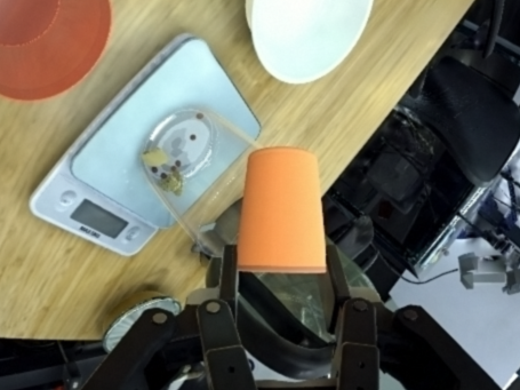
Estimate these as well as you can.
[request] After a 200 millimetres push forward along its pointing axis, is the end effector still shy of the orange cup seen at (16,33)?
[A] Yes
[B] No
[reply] [B] No
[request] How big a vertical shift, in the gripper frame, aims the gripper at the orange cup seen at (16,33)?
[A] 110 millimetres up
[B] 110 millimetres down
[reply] [A] 110 millimetres up
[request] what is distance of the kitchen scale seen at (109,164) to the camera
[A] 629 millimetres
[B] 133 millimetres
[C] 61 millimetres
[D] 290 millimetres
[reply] [D] 290 millimetres
